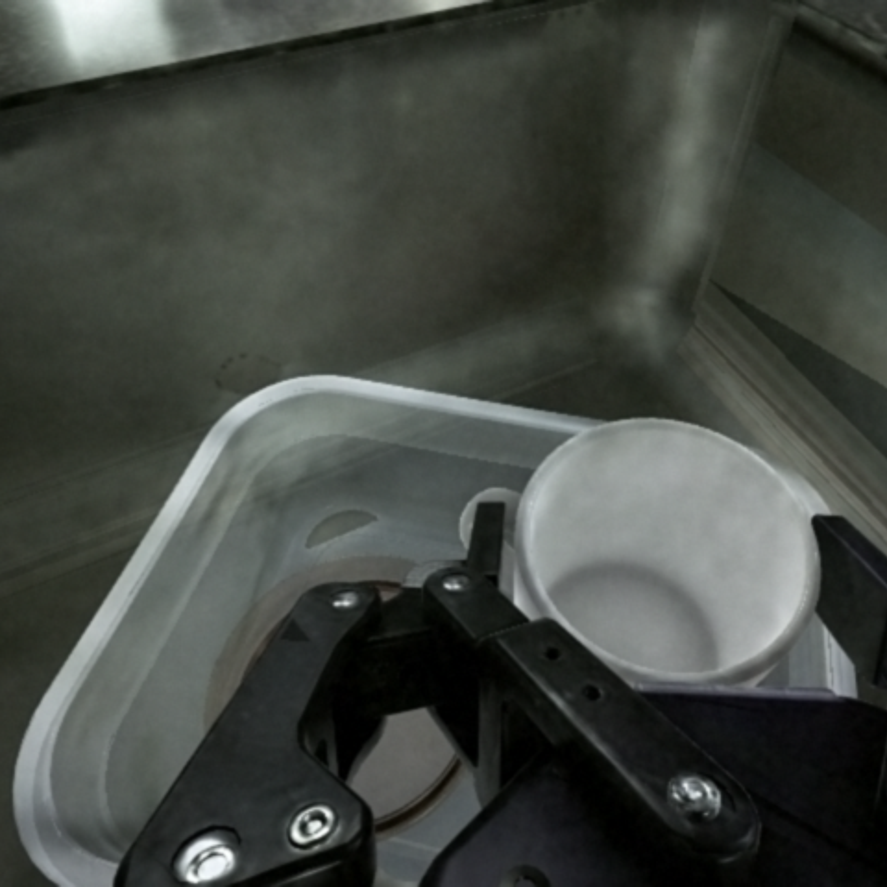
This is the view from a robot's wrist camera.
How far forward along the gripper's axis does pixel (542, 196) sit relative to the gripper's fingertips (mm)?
106
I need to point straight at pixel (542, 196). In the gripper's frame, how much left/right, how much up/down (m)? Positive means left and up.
(+0.028, +0.085)
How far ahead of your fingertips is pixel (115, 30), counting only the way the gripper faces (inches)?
1.7
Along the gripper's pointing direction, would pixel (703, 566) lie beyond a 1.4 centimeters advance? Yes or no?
Yes
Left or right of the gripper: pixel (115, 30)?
left
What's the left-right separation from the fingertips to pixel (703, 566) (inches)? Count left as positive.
-0.9
